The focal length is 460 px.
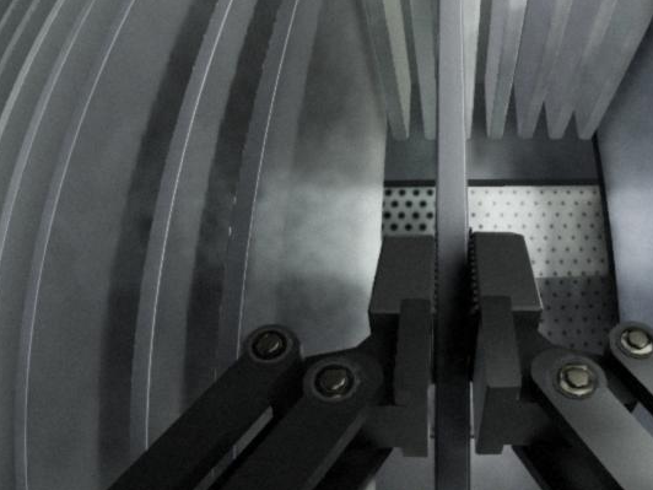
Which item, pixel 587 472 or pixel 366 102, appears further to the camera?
pixel 366 102

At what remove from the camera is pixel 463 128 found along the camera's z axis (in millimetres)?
80

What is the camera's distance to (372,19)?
0.207 metres

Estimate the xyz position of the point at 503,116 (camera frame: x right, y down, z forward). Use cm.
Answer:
(11.3, -8.4, 27.5)

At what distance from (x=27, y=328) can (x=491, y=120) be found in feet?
0.917

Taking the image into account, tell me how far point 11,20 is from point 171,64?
98 millimetres

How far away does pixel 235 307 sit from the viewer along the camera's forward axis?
0.098 m

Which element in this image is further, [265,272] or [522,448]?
[265,272]

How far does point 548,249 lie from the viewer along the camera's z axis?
0.288 metres

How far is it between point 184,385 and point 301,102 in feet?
0.277

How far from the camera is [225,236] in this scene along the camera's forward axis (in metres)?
0.138

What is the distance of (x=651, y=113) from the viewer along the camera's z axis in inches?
7.59

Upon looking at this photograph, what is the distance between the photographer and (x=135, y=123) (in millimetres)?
156

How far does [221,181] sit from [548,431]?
0.362 feet

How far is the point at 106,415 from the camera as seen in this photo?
5.52 inches

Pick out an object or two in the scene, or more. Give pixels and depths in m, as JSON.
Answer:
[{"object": "thin grey panel", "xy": [454, 125], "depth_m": 0.081}]

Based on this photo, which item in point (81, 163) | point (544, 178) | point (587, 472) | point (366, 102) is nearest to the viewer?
point (587, 472)

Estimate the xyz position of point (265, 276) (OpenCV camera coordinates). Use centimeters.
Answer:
(-1.5, 0.8, 11.1)
